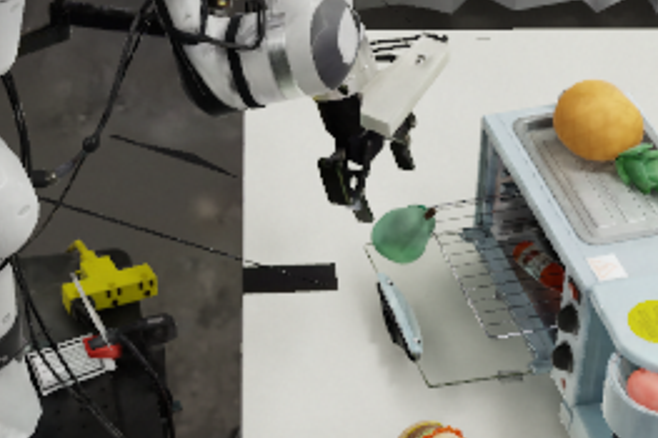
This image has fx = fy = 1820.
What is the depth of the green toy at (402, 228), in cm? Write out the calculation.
True size ≈ 7.2 cm
Edges: (389, 260), (413, 205)
Size in the image = sqrt((413 - 389)^2 + (260 - 205)^2) = 60 px
Distance = focal length * true size / size in the image = 1820 * 7.2 / 60 = 218.4 cm
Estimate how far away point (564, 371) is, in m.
1.95
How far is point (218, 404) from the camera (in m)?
3.07
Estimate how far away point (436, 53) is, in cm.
196.3
